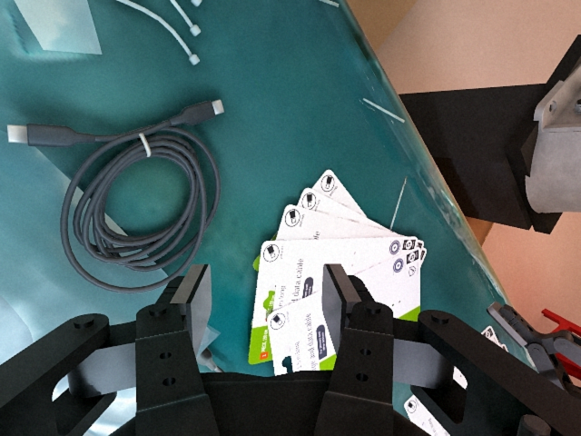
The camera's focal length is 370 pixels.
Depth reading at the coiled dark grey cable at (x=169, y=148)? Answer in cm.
22.0 cm

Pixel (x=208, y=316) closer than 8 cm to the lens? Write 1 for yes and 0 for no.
0

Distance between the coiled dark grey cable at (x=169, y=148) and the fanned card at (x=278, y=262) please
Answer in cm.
11.7 cm

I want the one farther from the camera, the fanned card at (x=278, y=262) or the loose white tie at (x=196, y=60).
the fanned card

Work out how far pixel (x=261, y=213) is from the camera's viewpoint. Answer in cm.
27.9 cm

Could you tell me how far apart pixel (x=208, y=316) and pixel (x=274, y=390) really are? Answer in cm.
7.6 cm

